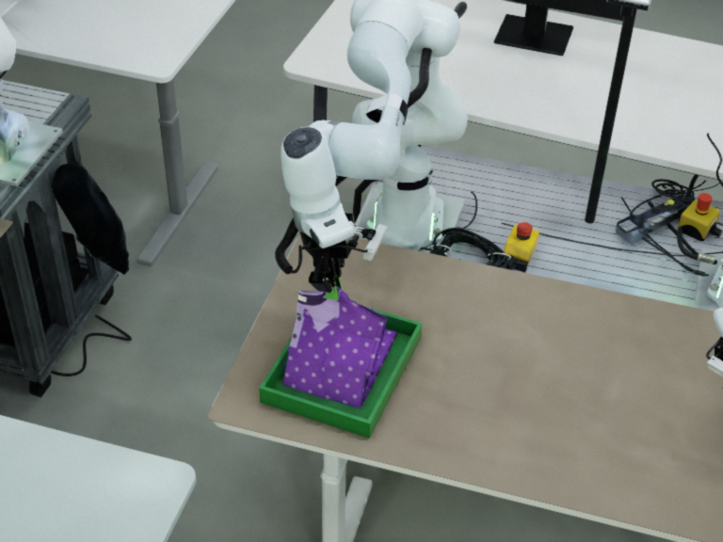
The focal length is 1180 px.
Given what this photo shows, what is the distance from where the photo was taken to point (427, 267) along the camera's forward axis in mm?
2606

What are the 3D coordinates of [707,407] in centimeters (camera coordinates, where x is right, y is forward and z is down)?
(68.0, 232.0, 26.9)

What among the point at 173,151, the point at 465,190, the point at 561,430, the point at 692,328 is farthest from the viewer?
the point at 173,151

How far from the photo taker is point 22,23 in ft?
11.49

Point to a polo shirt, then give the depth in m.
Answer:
(351, 331), 2.276 m

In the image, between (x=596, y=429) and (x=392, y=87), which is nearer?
(x=392, y=87)

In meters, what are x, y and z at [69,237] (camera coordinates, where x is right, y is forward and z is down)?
(-0.862, 3.479, -0.099)

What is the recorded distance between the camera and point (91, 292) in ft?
11.79

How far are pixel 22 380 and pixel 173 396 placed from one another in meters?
0.46

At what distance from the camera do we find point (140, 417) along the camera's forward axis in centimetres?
339.9

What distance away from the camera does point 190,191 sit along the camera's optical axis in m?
4.12

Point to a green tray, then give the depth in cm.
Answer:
(280, 396), 226.9 cm

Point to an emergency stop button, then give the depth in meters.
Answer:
(700, 218), 2.878 meters

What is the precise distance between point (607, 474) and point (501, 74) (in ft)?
4.50

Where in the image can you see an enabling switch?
[657,214]

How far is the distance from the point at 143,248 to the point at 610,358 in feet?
6.39

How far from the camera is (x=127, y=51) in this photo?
3.40 m

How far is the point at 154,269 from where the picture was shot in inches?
152.05

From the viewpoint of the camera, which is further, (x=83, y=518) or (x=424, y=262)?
(x=424, y=262)

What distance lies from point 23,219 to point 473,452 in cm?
145.4

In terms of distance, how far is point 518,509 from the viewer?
125.48 inches

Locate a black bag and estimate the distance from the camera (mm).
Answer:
(103,239), 3240 mm
